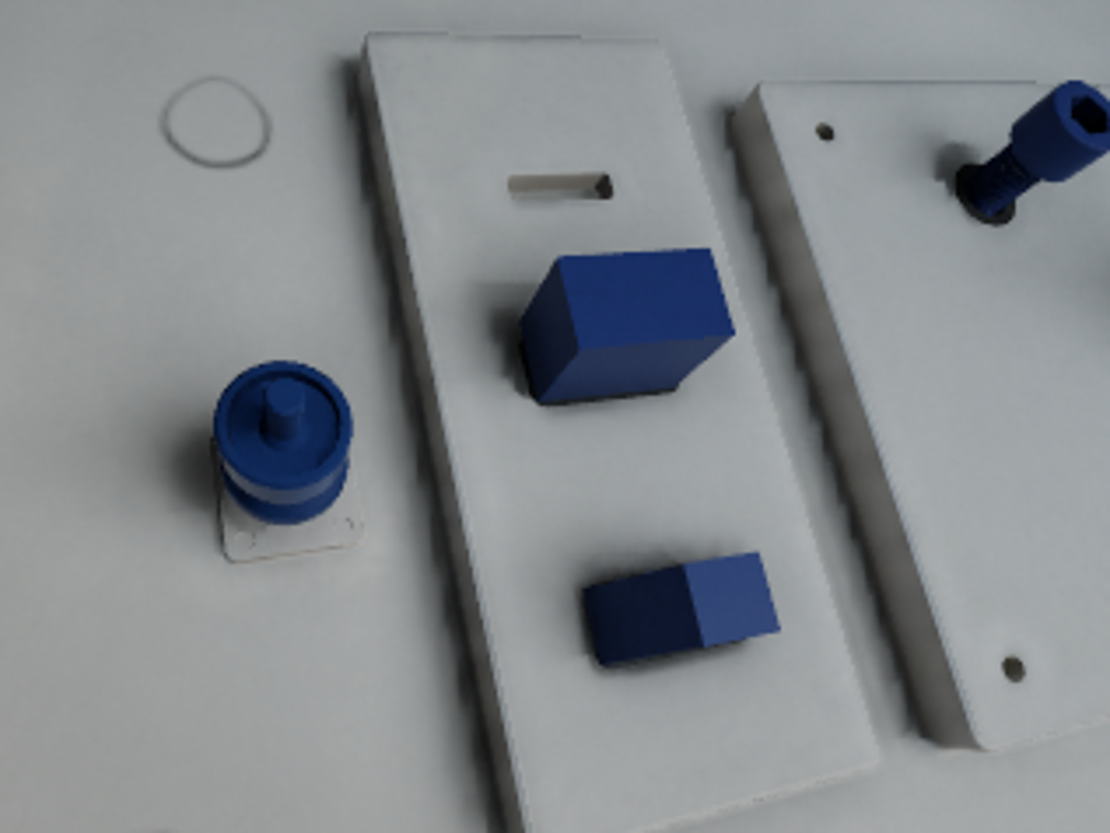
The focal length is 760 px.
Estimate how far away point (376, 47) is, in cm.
11.2
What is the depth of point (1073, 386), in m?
0.13
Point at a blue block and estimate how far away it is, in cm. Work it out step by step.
Location: (660, 295)
Edges: (521, 332), (728, 309)
Span in pixels = √((728 − 521)² + (332 − 309)²) = 208 px
Real span ≈ 2.6 cm
Distance = focal length × real span ÷ span in pixels = 760 × 2.6 ÷ 208 = 9.5 cm
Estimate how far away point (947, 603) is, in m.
0.11
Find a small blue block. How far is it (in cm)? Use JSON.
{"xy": [702, 603], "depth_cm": 8.2}
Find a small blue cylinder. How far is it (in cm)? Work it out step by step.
Location: (285, 411)
Edges: (217, 442), (350, 442)
Span in pixels = 350 − 217 = 133 px
Real span ≈ 1.3 cm
Distance = focal length × real span ÷ span in pixels = 760 × 1.3 ÷ 133 = 7.4 cm
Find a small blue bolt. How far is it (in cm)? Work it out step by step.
Location: (1066, 117)
Edges: (1018, 119), (1060, 181)
Span in pixels = √((1060 − 1018)² + (181 − 119)²) = 75 px
Real span ≈ 1.2 cm
Distance = focal length × real span ÷ span in pixels = 760 × 1.2 ÷ 75 = 12.2 cm
